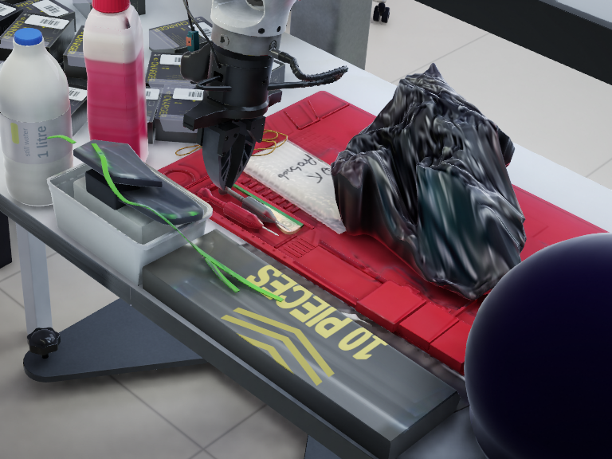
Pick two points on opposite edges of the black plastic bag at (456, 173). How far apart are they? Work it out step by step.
Actual size ≈ 18.5 cm
Opposite edges: (385, 246), (500, 129)
Apparent size = √((500 - 385)² + (246 - 129)²) = 164 px
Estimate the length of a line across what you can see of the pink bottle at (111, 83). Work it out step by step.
Actual size ≈ 7.1 cm
Opposite edges: (86, 85), (144, 82)
Apparent size = √((144 - 86)² + (85 - 82)²) = 58 px
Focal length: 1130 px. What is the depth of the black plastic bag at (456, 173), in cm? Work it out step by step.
Distance = focal length × actual size / apparent size = 1130 × 18.5 / 164 = 127.5 cm
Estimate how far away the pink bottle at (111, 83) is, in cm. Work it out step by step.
Distance = focal length × actual size / apparent size = 1130 × 7.1 / 58 = 138.3 cm
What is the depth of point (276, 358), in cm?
109.9
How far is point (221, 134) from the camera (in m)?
1.236
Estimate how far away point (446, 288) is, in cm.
123.4
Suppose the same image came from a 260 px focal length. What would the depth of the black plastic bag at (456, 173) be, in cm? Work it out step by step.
Distance = focal length × actual size / apparent size = 260 × 18.5 / 164 = 29.3 cm
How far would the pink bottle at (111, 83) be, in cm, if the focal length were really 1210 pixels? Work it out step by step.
Distance = focal length × actual size / apparent size = 1210 × 7.1 / 58 = 148.1 cm
